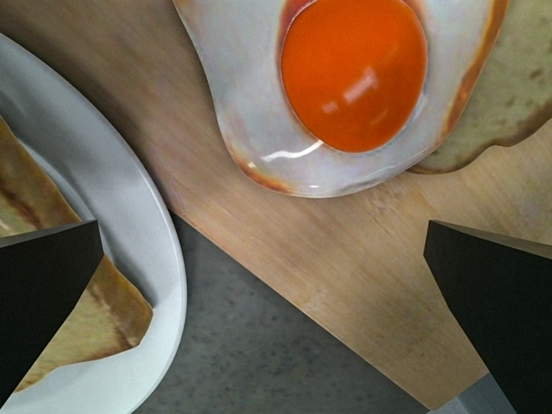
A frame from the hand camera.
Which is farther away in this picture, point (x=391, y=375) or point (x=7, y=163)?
Point (x=391, y=375).

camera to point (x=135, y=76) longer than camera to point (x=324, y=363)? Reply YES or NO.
NO.

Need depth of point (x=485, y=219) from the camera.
Approx. 134 millimeters.

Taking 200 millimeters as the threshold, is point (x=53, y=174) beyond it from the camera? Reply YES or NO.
NO.

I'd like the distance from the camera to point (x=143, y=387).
Approx. 144 millimeters.

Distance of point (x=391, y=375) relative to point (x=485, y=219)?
Approx. 89 millimeters.

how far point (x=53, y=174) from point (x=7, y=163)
Approx. 26 millimeters.

